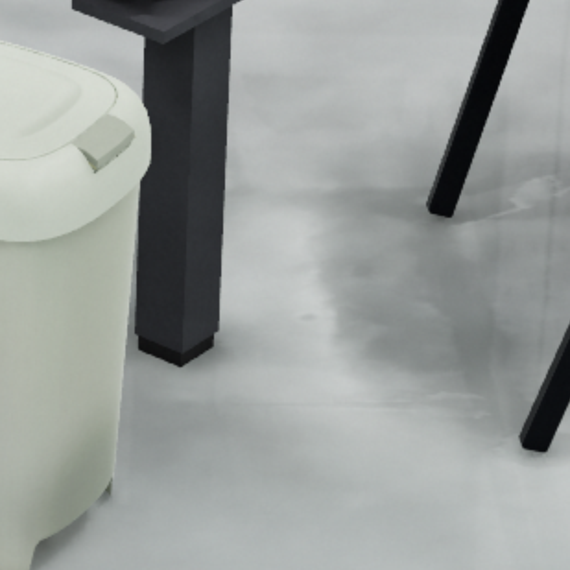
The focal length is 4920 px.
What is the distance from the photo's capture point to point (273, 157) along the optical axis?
4914mm

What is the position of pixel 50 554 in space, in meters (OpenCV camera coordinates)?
(-0.203, 0.233, 4.264)

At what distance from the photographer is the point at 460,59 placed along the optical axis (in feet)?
16.79

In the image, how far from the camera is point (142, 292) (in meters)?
4.54

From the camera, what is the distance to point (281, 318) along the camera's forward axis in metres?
4.64

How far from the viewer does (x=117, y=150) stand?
4078 millimetres

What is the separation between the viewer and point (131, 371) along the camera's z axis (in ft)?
14.89

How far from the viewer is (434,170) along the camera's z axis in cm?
490.5

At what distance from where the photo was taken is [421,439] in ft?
14.62

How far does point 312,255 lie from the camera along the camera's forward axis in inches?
186.78
